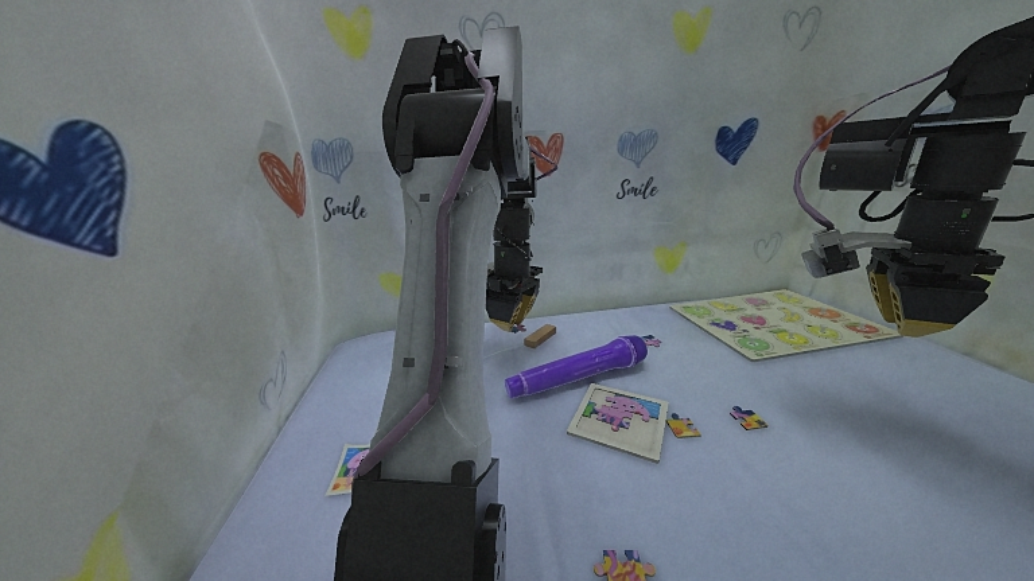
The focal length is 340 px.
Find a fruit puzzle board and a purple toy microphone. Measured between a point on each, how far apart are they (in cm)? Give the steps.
Fruit puzzle board: pixel (815, 347), depth: about 57.0 cm
Purple toy microphone: pixel (514, 386), depth: about 48.6 cm
Offset in the image plane: about 50.4 cm
Depth offset = 57.0 - 48.6 = 8.4 cm
Distance = sqrt(offset in the image plane^2 + depth offset^2) = sqrt(50.4^2 + 8.4^2) = 51.1 cm
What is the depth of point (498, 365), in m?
0.588
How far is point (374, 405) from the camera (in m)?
0.507
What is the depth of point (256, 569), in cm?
30.4
